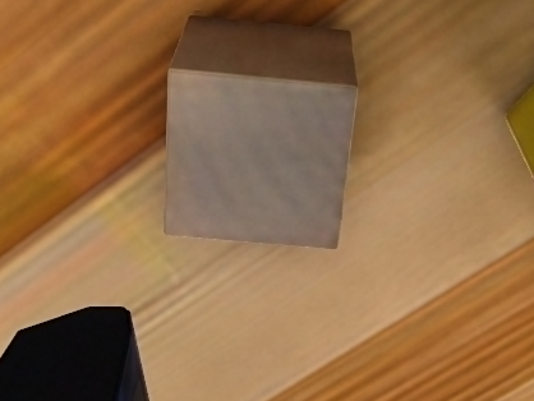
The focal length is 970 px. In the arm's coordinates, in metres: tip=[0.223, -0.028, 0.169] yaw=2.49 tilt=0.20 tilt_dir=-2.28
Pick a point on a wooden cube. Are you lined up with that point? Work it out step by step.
Wooden cube: at (231, 92)
Going straight down, the gripper lands at: (346, 112)
Gap right in the picture ≈ -0.019 m
Gap up in the picture ≈ 0.015 m
Picture right, in the arm's axes = (cos(yaw), sin(yaw)) = (cos(2.49), sin(2.49)) = (-0.795, 0.606)
Picture up, in the arm's axes = (-sin(yaw), cos(yaw)) = (-0.606, -0.795)
Move = gap right · picture right + gap up · picture up = -0.019 · (-0.795, 0.606) + 0.015 · (-0.606, -0.795) = (0.006, -0.023) m
Target = tip + move = (0.223, -0.028) + (0.006, -0.023) = (0.229, -0.051) m
Length of the move = √(0.006² + (-0.023)²) = 0.024 m
Lined up (within 0.02 m)? 0.024 ≥ 0.02, so no
